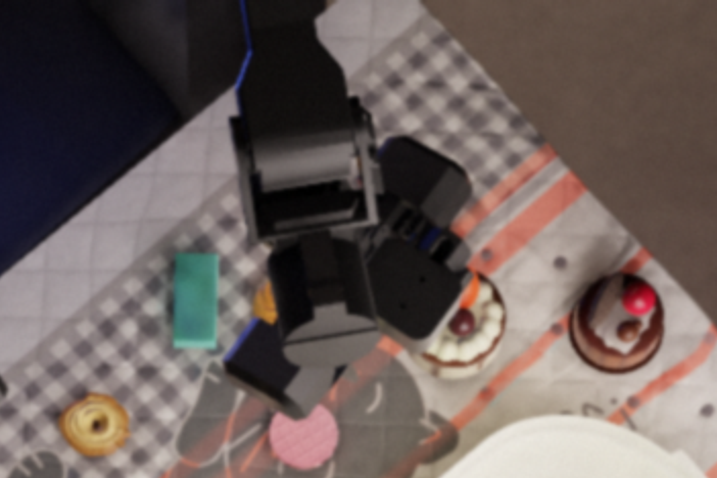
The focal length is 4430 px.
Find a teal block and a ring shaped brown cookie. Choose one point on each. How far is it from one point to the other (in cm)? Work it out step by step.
Teal block: pixel (190, 284), depth ~ 287.4 cm
Ring shaped brown cookie: pixel (78, 419), depth ~ 286.4 cm
Difference across the image ~ 11.4 cm
Depth difference = 287.4 - 286.4 = 1.0 cm
Straight-line distance = sqrt(difference across the image**2 + depth difference**2) = sqrt(11.4**2 + 1.0**2) = 11.4 cm
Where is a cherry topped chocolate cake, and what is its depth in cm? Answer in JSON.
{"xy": [624, 338], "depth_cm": 281.6}
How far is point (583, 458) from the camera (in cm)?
284.5
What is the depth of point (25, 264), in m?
2.898
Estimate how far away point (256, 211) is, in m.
2.575
